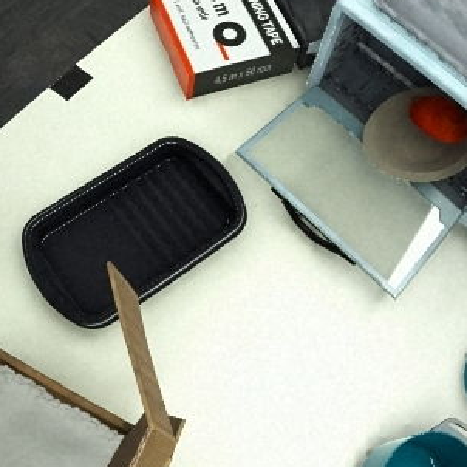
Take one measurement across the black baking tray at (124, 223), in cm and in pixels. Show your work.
True span ≈ 25.9 cm
Edges: (39, 292), (225, 167)
Apparent span = √((225 − 39)² + (292 − 167)²) = 224 px
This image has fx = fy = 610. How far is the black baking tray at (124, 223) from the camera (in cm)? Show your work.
Depth = focal length × true span ÷ apparent span = 610 × 25.9 ÷ 224 = 70.5 cm
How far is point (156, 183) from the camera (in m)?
0.735
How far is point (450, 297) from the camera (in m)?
0.700
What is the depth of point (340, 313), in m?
0.680
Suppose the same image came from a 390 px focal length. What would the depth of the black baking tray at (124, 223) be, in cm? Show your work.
Depth = focal length × true span ÷ apparent span = 390 × 25.9 ÷ 224 = 45.1 cm
